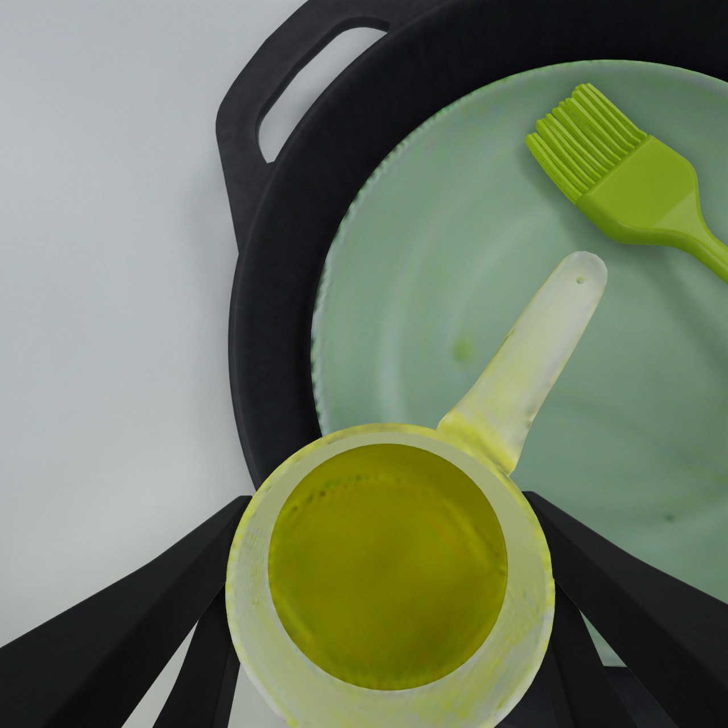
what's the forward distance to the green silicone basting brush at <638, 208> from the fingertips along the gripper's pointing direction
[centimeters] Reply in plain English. In the gripper's forward direction, the gap from the tips to the green silicone basting brush at <638, 208> measures 7.4 cm.
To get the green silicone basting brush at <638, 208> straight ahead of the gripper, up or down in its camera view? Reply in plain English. To aim directly at the green silicone basting brush at <638, 208>, the end effector must shift, in its own camera frame, up.
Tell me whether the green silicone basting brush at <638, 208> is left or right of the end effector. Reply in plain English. Compared with the jaws, the green silicone basting brush at <638, 208> is off to the right.
